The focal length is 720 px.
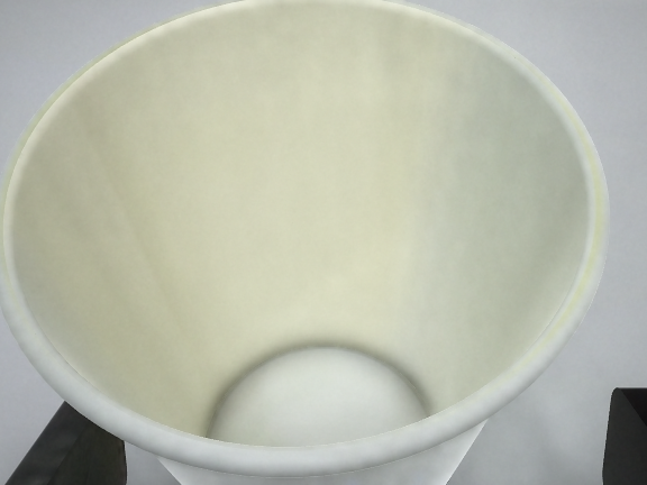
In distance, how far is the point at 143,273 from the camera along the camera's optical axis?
145 millimetres

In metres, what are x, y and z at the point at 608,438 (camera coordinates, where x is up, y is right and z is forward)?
(-0.035, 0.050, 0.126)

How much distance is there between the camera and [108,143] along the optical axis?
12.6 centimetres

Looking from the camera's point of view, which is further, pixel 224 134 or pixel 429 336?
pixel 429 336

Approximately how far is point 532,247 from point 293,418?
0.09m

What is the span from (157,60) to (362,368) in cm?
10.3

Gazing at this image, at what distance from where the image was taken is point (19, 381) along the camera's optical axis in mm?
206

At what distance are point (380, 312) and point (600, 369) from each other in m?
0.07

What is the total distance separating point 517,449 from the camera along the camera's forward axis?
18.8 centimetres

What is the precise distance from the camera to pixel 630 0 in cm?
31.6

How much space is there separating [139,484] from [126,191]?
0.290ft

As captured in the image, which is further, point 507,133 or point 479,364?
point 479,364

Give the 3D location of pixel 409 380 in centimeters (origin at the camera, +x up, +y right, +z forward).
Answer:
(-3.7, 2.3, 19.4)

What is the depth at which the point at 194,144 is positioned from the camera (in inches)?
5.64

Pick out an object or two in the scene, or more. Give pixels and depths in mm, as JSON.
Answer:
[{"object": "white paper cup", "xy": [446, 214], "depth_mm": 150}]

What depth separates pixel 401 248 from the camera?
167mm

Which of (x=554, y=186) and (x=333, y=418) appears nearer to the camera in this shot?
(x=554, y=186)

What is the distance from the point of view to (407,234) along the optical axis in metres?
0.16
